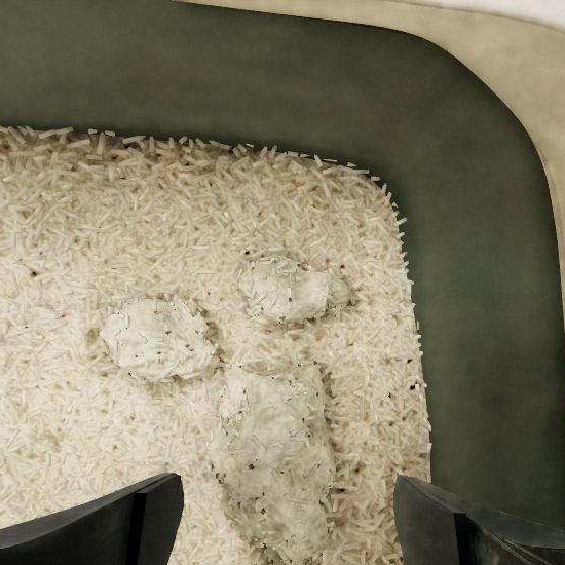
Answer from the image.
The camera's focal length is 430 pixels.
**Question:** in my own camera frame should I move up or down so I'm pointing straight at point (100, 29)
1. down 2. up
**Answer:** 2.

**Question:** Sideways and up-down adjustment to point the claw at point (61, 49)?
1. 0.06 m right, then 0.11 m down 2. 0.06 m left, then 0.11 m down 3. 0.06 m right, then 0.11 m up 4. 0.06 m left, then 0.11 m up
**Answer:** 4.

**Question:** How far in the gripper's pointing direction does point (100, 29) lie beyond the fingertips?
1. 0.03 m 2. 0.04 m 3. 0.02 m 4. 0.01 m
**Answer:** 2.

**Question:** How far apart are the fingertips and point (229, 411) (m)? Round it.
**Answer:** 0.04 m

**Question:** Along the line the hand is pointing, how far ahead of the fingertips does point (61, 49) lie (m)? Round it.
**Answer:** 0.05 m

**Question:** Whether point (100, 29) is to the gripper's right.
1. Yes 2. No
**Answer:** 2.

